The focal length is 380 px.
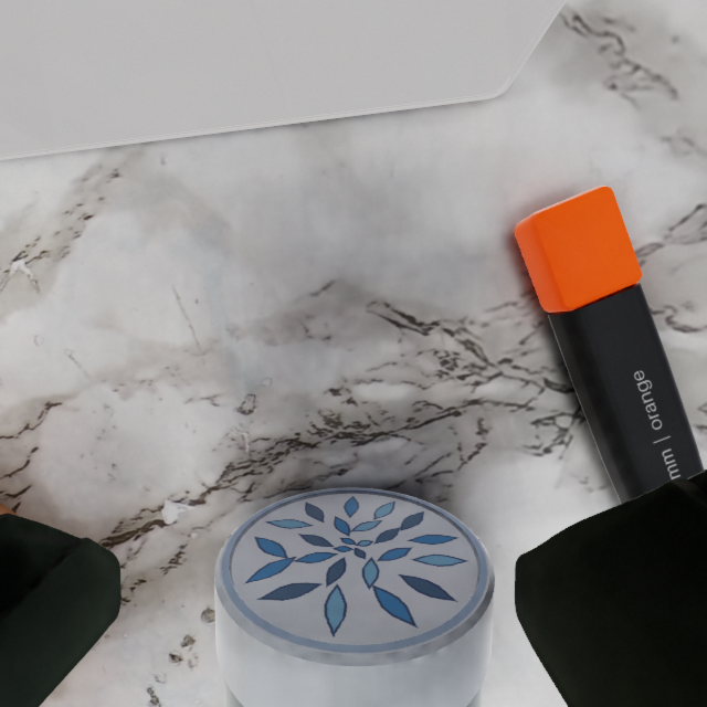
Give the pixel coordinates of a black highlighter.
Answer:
[625, 356]

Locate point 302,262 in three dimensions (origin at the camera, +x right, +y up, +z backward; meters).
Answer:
(-0.016, 0.029, -0.120)

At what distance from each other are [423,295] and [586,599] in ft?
0.274

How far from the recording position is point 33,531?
0.066m

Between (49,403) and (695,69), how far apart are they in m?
0.225

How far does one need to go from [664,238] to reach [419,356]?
0.275 feet

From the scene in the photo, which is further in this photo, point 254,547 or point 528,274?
point 528,274

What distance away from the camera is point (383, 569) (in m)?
0.085

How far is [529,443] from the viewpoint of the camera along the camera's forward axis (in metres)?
0.124

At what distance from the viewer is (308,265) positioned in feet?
0.395

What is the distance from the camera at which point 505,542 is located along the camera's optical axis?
12.6 cm

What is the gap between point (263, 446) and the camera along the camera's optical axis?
12.4cm

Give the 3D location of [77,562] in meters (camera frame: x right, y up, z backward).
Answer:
(-0.054, -0.041, -0.075)

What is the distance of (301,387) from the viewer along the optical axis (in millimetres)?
123

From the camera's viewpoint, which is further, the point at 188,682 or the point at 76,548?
the point at 188,682

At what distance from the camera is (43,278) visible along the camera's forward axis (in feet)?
0.398

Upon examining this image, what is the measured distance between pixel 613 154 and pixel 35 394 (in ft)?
0.644
